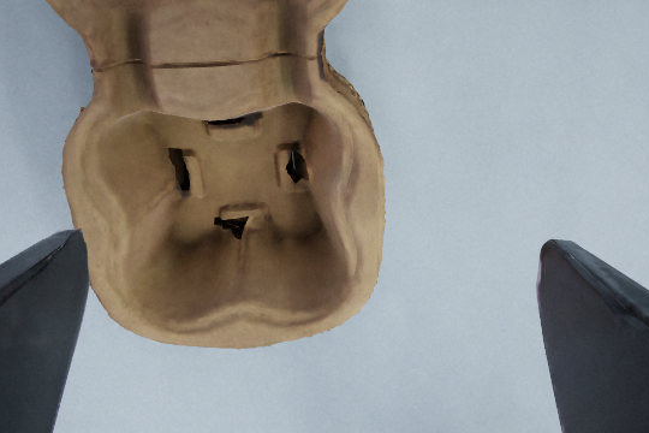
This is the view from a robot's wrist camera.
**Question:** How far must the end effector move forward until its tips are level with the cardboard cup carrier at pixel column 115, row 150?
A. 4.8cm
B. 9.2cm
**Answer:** B

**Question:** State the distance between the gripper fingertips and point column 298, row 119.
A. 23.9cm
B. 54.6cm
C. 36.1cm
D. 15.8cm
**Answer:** D

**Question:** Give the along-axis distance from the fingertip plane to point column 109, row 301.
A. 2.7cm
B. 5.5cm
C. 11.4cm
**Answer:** B

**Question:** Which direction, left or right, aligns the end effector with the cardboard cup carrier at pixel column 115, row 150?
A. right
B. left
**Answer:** B

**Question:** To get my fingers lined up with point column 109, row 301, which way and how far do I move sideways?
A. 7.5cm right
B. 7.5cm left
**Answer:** B

